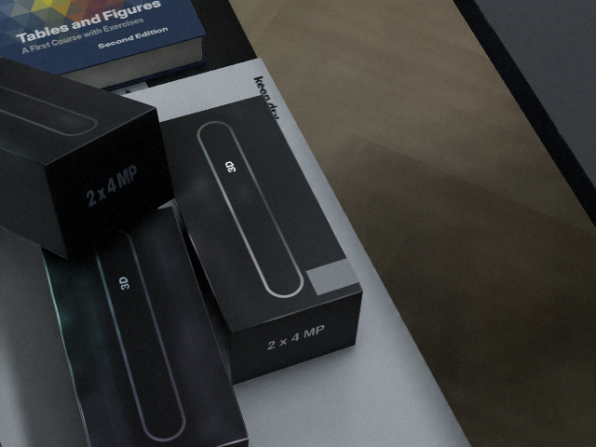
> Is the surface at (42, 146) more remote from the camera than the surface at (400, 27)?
No.
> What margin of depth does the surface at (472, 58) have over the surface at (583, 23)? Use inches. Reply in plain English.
The depth gap between the surface at (583, 23) and the farther surface at (472, 58) is 40.2 inches.
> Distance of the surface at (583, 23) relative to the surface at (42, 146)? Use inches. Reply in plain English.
distance from the surface at (42, 146) to the surface at (583, 23) is roughly 15.1 inches
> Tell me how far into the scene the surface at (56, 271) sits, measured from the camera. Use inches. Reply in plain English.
From the viewpoint of this photo, the surface at (56, 271) is 33.9 inches away.
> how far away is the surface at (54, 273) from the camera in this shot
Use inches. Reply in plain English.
The surface at (54, 273) appears at a camera distance of 33.9 inches.
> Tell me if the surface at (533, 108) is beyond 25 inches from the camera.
Yes.
